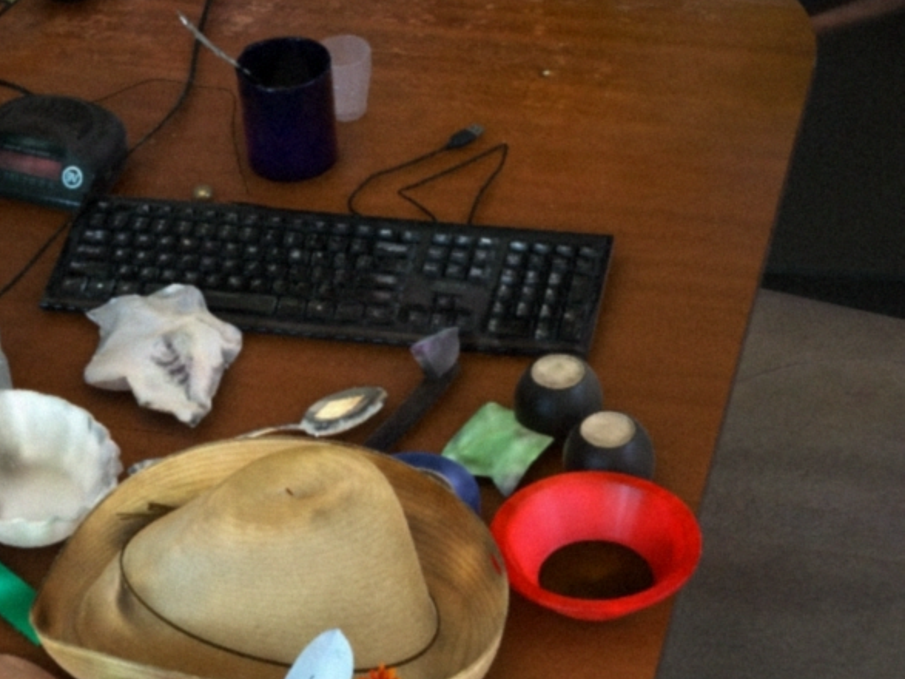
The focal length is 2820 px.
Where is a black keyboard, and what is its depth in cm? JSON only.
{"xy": [407, 278], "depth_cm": 226.9}
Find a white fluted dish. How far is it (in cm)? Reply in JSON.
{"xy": [3, 445], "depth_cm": 214.3}
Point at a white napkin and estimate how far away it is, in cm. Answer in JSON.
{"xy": [148, 349], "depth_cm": 221.3}
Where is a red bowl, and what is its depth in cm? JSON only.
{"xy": [603, 525], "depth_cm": 203.7}
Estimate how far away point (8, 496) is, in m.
2.121
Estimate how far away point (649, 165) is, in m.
2.390
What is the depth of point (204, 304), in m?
2.263
